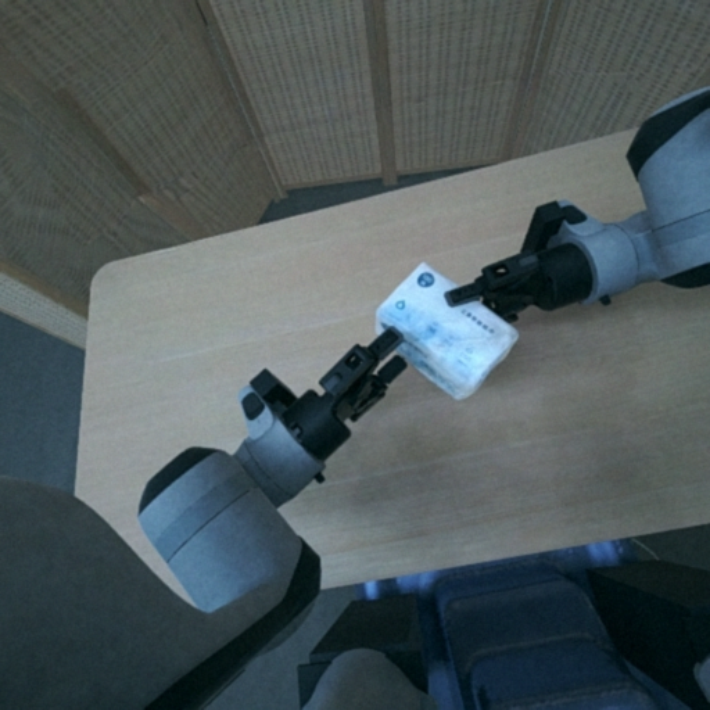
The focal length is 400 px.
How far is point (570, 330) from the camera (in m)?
0.65
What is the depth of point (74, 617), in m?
0.14
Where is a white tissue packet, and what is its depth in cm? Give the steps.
Position in the image: (477, 340)
Edges: (392, 293), (492, 369)
Size in pixels = √((492 − 392)² + (369 − 293)²) = 126 px
Physical size ≈ 14.5 cm
Distance from the camera = focal length × physical size ÷ size in pixels = 400 × 14.5 ÷ 126 = 46.0 cm
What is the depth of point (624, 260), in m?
0.44
